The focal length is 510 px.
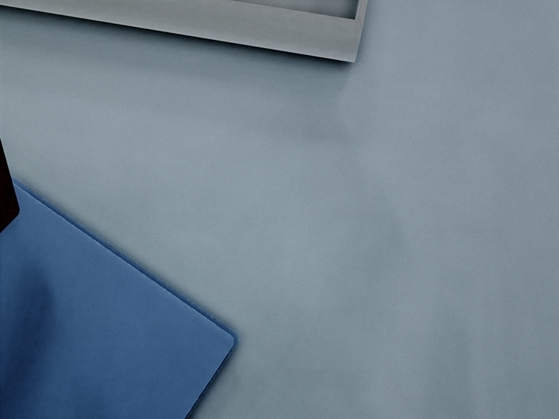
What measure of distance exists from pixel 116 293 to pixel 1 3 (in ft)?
0.284

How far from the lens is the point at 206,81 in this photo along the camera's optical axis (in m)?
0.142

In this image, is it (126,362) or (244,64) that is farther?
(244,64)

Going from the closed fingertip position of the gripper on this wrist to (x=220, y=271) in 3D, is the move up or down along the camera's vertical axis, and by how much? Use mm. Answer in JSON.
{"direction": "down", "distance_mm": 23}

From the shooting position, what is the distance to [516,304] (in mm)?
128

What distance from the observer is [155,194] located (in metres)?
0.136

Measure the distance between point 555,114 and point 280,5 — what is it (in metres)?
0.081

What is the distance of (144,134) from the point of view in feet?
0.458

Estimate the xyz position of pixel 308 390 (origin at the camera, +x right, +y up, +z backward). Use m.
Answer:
(0.007, -0.045, -0.126)

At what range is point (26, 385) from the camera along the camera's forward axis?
11.8cm

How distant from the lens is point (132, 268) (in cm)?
12.2

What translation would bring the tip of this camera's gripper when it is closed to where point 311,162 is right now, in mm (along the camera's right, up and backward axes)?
(5, 6, -57)

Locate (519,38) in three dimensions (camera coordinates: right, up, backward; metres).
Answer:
(0.067, 0.047, -0.141)

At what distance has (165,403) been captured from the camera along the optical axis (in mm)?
116

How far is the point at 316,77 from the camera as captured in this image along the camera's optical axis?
141 millimetres

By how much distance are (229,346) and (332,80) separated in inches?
2.99

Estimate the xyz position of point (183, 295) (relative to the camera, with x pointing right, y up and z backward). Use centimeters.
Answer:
(-2.5, -2.2, -13.2)

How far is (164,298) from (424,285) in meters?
0.065

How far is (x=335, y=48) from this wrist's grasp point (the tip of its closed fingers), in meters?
0.059

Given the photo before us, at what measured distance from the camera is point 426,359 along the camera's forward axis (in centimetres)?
12.7

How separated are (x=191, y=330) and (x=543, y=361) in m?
0.087

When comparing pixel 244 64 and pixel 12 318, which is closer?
pixel 12 318

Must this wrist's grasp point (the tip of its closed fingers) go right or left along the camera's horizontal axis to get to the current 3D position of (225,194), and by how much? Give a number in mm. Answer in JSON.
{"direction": "left", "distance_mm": 18}
